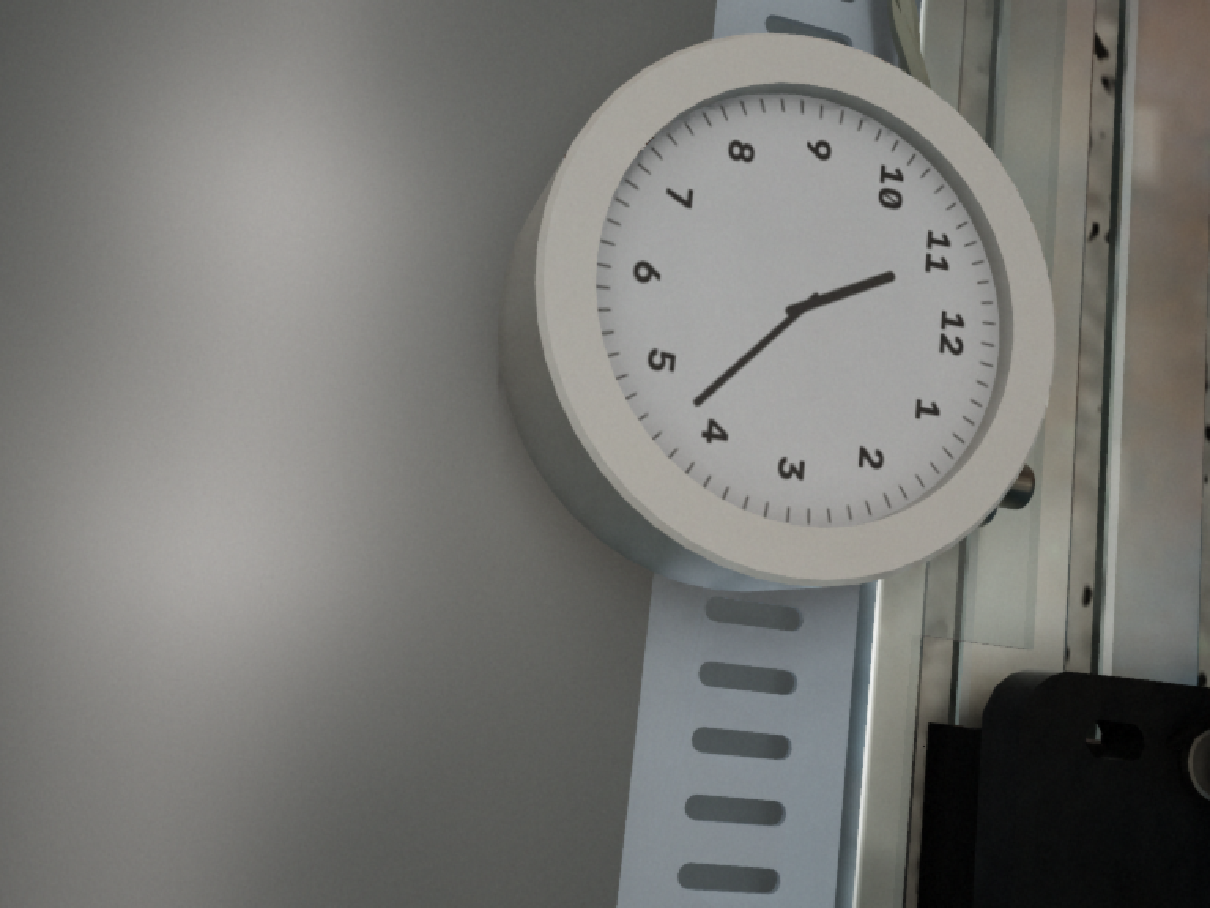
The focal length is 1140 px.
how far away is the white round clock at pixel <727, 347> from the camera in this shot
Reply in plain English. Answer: It's roughly 16.7 centimetres from the lens.
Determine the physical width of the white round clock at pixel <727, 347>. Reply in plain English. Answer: Around 8.6 centimetres across.
